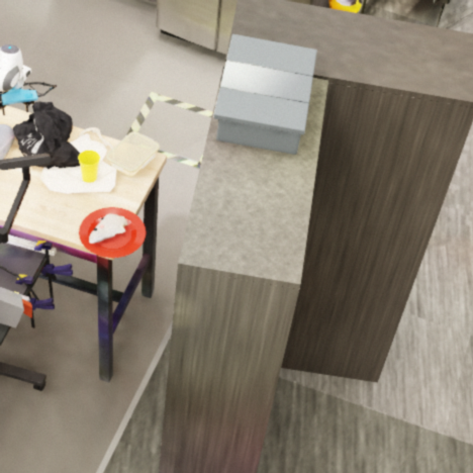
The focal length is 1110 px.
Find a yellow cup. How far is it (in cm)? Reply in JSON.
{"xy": [92, 160], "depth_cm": 456.3}
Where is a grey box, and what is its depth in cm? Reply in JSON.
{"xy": [256, 106], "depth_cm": 356.8}
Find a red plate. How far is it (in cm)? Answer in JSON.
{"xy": [121, 243], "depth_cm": 441.4}
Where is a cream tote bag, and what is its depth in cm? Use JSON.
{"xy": [67, 182], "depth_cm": 456.2}
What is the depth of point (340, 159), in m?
4.219
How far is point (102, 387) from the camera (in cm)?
511.8
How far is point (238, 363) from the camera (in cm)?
365.4
